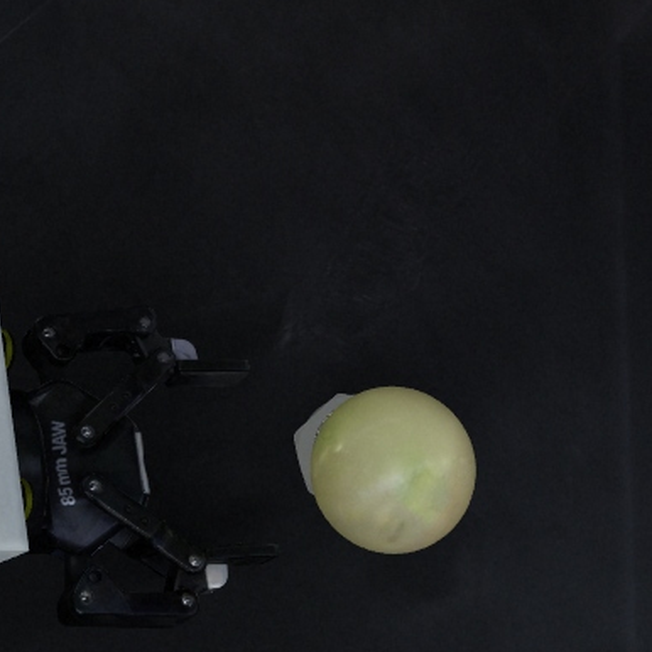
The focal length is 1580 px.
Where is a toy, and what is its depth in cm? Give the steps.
Pixel: (360, 445)
Endpoints: (321, 508), (460, 422)
Size in the image = √((460 − 321)² + (508 − 422)²) = 163 px
True size ≈ 7.1 cm
Depth = focal length × true size ÷ size in the image = 1580 × 7.1 ÷ 163 = 68.8 cm
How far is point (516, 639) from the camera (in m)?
0.834
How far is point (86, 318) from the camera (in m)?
0.733
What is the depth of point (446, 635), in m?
0.834
